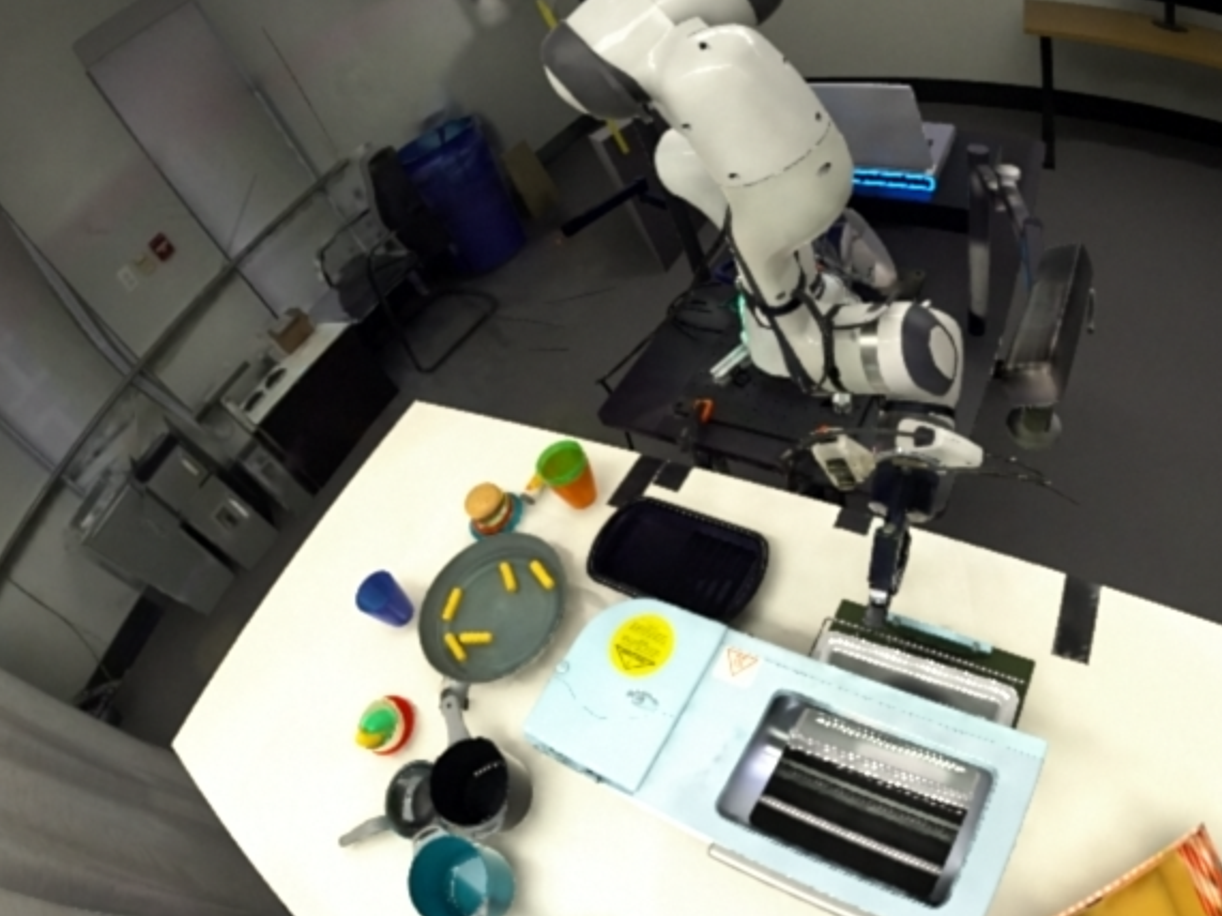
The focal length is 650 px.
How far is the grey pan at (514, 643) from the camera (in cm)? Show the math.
True size ≈ 25.0 cm
Edge pixels: (434, 667), (553, 548)
Apparent size = sqrt((553 - 434)^2 + (667 - 548)^2) = 168 px
Distance = focal length * true size / apparent size = 650 * 25.0 / 168 = 96.7 cm
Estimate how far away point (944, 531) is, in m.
1.569
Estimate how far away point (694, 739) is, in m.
0.547
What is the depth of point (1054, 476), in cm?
152.8
